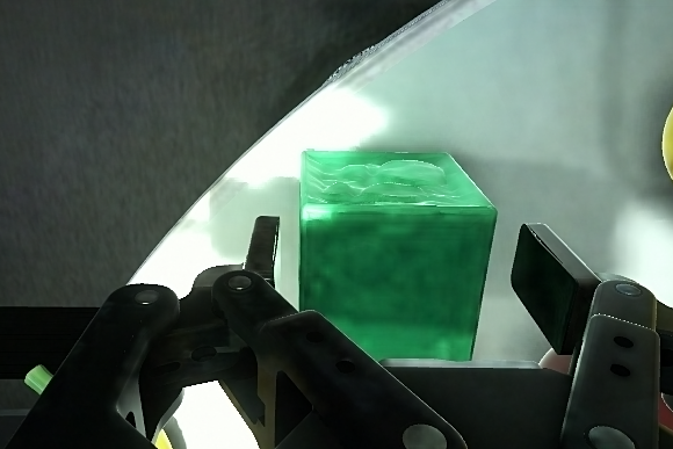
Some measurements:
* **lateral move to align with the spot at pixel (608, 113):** right: 79 millimeters
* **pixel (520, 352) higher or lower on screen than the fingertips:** lower
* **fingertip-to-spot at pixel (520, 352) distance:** 101 millimeters
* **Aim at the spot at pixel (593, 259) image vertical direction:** down
